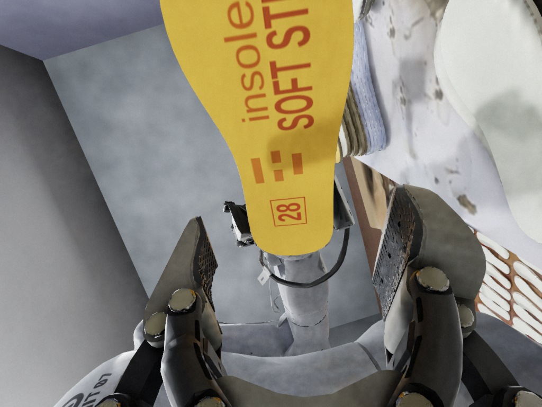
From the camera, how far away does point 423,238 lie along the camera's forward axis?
0.270 feet

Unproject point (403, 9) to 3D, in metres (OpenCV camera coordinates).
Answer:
(0.120, -0.177, 0.260)

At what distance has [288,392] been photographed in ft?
1.058

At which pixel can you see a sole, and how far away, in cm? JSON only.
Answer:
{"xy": [500, 301], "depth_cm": 146.2}

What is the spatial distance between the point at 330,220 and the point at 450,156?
0.495 ft

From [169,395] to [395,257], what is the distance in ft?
0.278

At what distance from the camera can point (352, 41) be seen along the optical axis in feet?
0.388

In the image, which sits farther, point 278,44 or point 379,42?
point 379,42

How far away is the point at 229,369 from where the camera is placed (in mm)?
367

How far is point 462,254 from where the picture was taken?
80 millimetres

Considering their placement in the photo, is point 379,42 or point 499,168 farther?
point 379,42

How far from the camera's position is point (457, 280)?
83mm

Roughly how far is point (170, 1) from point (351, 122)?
0.282 meters

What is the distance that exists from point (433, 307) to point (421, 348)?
1.1 cm

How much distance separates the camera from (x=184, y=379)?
63mm

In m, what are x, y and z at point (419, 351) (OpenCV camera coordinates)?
(0.034, 0.033, 0.064)

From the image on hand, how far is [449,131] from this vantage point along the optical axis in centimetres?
24.9

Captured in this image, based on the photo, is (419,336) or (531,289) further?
(531,289)
